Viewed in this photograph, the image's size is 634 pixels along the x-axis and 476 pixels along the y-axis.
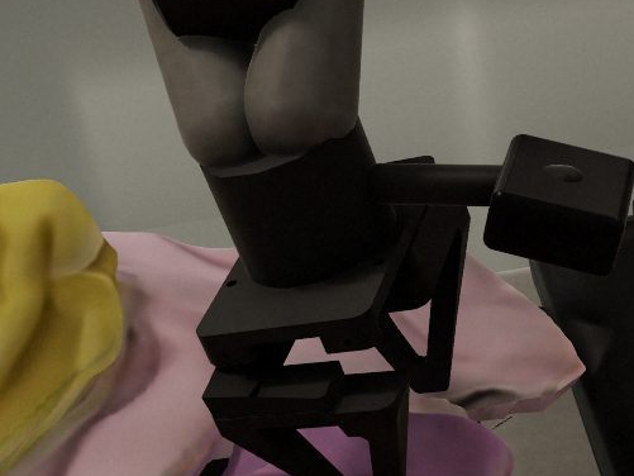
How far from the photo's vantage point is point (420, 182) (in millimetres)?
443

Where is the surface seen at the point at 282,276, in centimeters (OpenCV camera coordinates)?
(-1.2, 1.3, 45.2)

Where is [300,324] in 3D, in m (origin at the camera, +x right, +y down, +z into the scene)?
(-0.005, 0.028, 0.431)

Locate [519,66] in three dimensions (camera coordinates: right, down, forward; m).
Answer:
(0.275, -0.233, 1.835)

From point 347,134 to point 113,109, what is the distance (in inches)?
60.47

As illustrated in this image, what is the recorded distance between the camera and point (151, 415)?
496 mm

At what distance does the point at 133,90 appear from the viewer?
6.503 ft

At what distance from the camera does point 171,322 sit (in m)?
0.55

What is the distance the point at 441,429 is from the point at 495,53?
1423 mm

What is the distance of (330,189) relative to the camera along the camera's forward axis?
0.44 metres

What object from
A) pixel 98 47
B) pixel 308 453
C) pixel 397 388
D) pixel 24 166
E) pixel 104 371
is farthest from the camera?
pixel 98 47

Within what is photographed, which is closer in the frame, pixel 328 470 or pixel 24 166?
pixel 328 470

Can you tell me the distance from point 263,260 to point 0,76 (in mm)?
1751

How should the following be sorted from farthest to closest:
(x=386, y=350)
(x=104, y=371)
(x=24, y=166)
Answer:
(x=24, y=166), (x=386, y=350), (x=104, y=371)

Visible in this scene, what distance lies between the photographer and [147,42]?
2.13 m

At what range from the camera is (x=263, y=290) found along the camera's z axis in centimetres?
45.9

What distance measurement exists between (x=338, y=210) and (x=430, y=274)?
0.05m

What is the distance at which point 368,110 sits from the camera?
1.80 m

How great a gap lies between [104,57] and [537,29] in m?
0.68

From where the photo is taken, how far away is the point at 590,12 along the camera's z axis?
1945 mm

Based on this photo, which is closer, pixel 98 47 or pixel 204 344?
pixel 204 344

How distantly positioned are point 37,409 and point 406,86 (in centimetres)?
141.6
